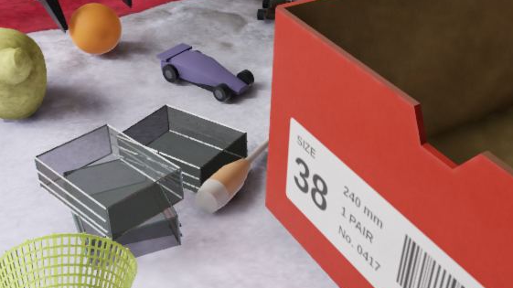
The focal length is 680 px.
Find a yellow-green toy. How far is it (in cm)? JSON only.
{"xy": [5, 77], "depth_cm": 41.9}
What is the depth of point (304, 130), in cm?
29.5
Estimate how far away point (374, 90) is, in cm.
24.5
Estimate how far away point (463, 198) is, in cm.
22.1
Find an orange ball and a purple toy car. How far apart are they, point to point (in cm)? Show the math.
Orange ball: pixel (90, 23), depth ≈ 51.2 cm
Purple toy car: pixel (200, 76), depth ≈ 48.4 cm
Gap in the image plane ≈ 9.6 cm
Depth gap = 51.2 − 48.4 = 2.8 cm
Total distance = √(gap in the image plane² + depth gap²) = √(9.6² + 2.8²) = 10.0 cm
